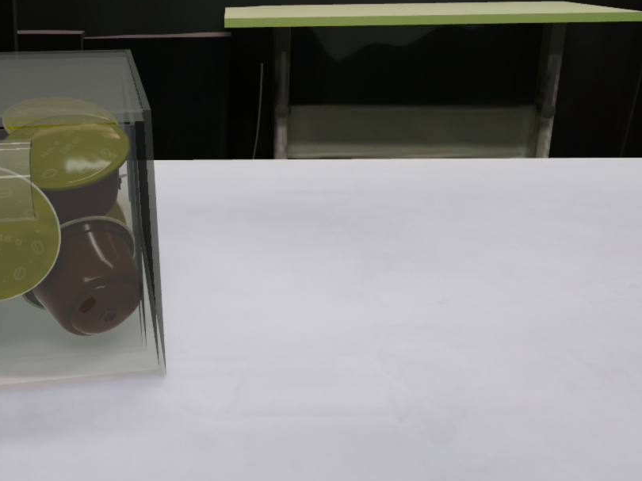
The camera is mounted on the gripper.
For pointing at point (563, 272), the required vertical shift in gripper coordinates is down.
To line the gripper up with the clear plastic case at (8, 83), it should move 11.0 centimeters left and 5.8 centimeters up.
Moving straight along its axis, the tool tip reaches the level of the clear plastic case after 24.2 centimeters.
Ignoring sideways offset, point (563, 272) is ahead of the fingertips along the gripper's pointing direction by 30.7 centimeters.
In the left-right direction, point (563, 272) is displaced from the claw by 17.2 centimeters right.
